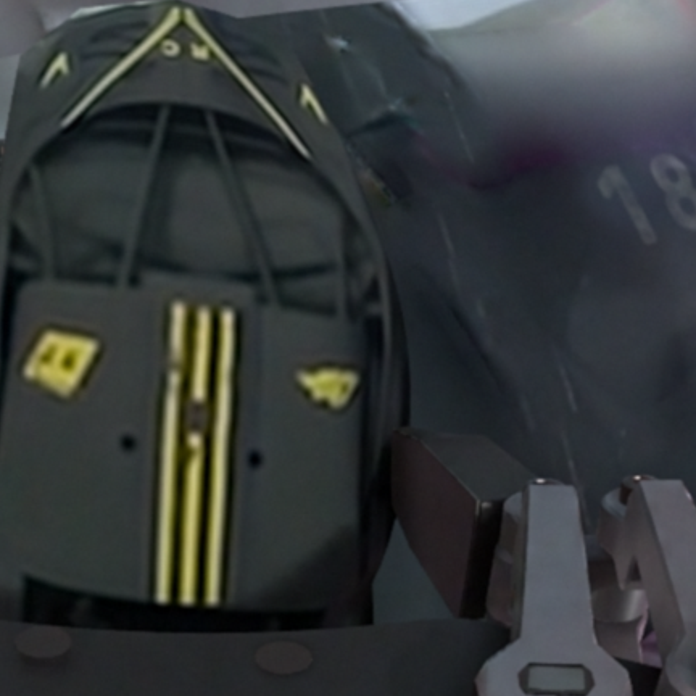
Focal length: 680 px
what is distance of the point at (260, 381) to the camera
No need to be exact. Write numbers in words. eleven centimetres
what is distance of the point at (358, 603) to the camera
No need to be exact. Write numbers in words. twelve centimetres
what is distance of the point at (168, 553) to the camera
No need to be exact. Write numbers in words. eleven centimetres
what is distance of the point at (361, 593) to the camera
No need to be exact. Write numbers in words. twelve centimetres
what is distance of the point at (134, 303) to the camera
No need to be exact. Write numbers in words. eleven centimetres
